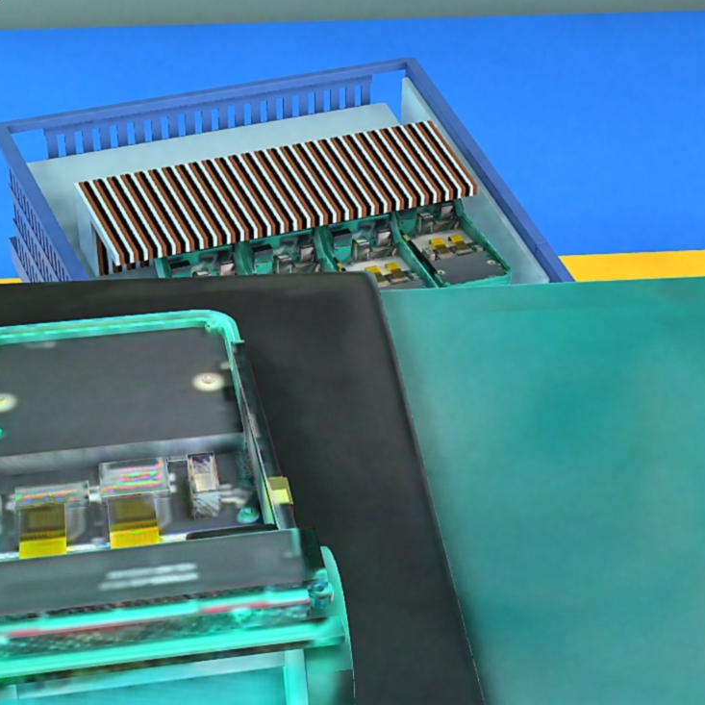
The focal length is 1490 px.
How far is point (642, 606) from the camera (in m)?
0.348
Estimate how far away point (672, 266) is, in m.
2.023
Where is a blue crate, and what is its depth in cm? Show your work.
Location: (166, 208)
Edge pixels: (7, 168), (496, 170)
Apparent size = √((496 − 7)² + (170 − 168)²) = 489 px
Real size ≈ 49.6 cm
Distance = focal length × real size / apparent size = 1490 × 49.6 / 489 = 151.1 cm
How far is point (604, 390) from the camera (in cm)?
42.1
